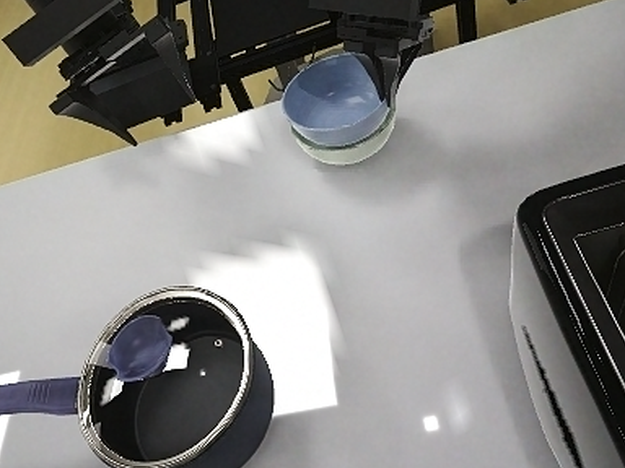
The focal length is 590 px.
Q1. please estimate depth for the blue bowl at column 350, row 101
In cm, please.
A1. The blue bowl at column 350, row 101 appears at a camera distance of 73.2 cm.

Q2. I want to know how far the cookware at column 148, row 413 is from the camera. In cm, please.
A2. The camera's distance to the cookware at column 148, row 413 comes out to 49.3 cm.

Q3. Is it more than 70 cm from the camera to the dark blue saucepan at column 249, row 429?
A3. no

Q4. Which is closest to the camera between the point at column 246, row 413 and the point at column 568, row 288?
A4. Depth-wise, of the point at column 246, row 413 and the point at column 568, row 288, the nearer is the point at column 568, row 288.

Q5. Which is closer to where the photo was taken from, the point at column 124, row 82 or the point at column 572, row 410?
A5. Measured from the camera, the closer of the point at column 124, row 82 and the point at column 572, row 410 is the point at column 572, row 410.

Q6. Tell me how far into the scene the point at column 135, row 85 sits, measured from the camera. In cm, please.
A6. The point at column 135, row 85 lies at roughly 86.8 cm from the camera.

